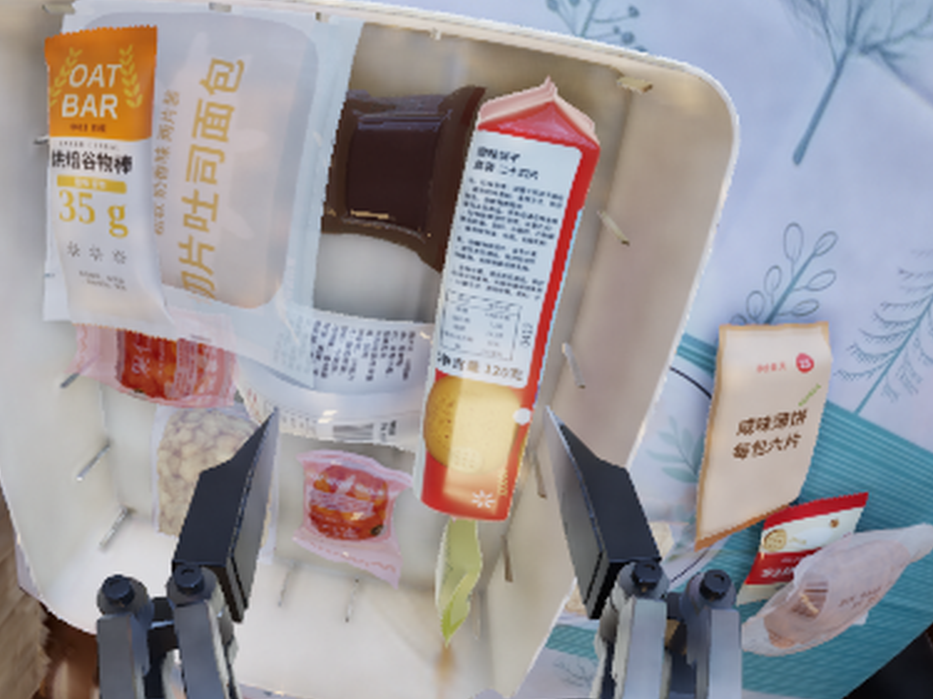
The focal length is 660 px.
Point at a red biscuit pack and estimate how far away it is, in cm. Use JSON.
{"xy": [488, 342], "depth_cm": 21.5}
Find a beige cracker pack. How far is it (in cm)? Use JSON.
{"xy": [775, 456], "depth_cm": 27.4}
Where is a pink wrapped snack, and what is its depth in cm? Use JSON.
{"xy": [352, 533], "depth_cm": 30.9}
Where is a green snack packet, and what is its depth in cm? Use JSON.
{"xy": [454, 550], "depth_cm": 29.3}
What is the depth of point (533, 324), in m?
0.210
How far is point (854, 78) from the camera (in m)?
0.217
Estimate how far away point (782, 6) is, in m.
0.212
